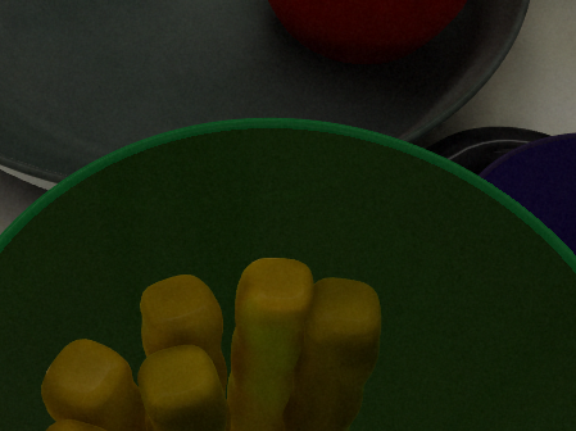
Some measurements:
Question: Given the gripper's current pointing direction, how far ahead of the fingertips is the yellow toy fry in meters?
Answer: About 0.014 m, forward only.

Question: how far left or right do the fingers have to go to be in line with the toy chip at pixel column 182, row 381
(Unit: meters)
Answer: I'd say 0.009 m left.

Question: Where's the yellow toy fry relative to the claw, left or right?
Answer: I'd say right.

Question: please estimate depth for the toy chip at pixel column 182, row 381
(Unit: meters)
Answer: It's 0.117 m away.

